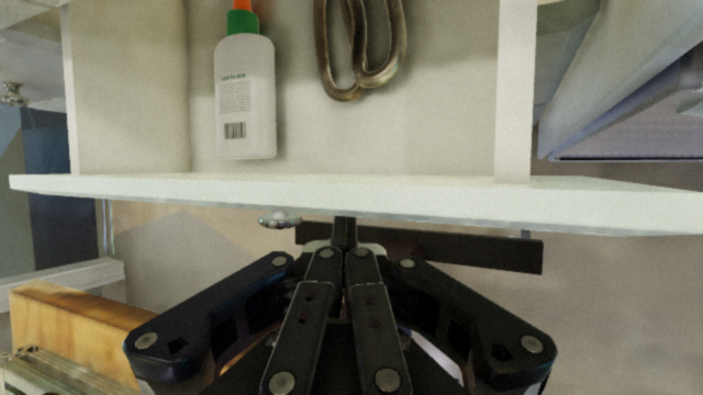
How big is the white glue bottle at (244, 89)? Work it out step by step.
Real span ≈ 11.8 cm
Edge pixels: (243, 9), (246, 159)
Span in pixels = sqrt((246 - 243)^2 + (159 - 9)^2) = 150 px
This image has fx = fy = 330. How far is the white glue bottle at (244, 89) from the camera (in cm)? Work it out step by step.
Depth = focal length * real span / span in pixels = 330 * 11.8 / 150 = 26.0 cm
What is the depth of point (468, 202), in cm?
10.7
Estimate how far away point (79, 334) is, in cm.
33.5
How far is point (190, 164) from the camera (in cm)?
33.4
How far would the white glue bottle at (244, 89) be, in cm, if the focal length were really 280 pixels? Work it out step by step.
Depth = focal length * real span / span in pixels = 280 * 11.8 / 150 = 22.0 cm
